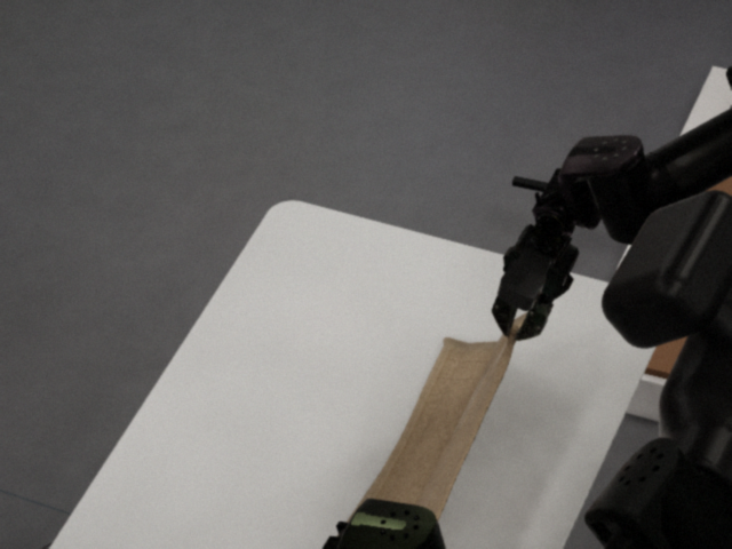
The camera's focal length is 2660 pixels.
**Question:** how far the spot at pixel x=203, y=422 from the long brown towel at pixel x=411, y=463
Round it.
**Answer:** about 29 centimeters

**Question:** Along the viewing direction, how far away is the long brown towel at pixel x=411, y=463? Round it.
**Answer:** about 347 centimeters

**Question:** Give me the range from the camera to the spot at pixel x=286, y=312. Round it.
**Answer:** about 369 centimeters

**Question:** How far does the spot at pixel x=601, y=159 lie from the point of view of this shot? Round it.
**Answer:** about 320 centimeters

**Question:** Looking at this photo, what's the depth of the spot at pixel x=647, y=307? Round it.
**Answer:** about 273 centimeters

